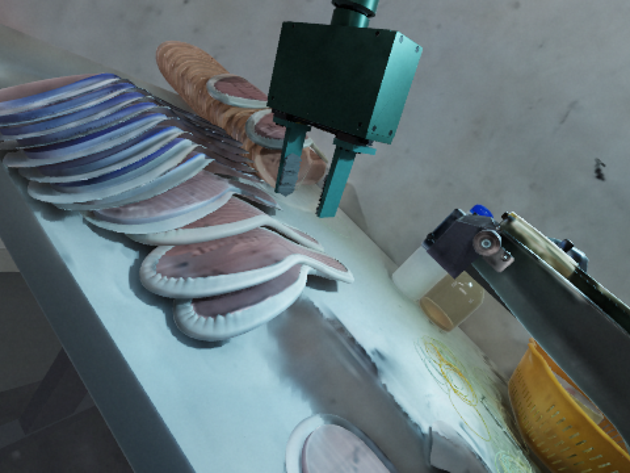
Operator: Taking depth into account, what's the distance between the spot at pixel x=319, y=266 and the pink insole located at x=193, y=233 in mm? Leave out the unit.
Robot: 126
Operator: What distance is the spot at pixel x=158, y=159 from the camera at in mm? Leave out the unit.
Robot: 264
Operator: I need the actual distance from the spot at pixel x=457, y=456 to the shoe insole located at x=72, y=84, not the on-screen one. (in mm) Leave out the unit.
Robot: 412
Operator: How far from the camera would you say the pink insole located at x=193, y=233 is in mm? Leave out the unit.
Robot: 267
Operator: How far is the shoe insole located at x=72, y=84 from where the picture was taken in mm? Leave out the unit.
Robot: 264
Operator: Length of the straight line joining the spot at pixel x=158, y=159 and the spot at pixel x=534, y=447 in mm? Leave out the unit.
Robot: 490
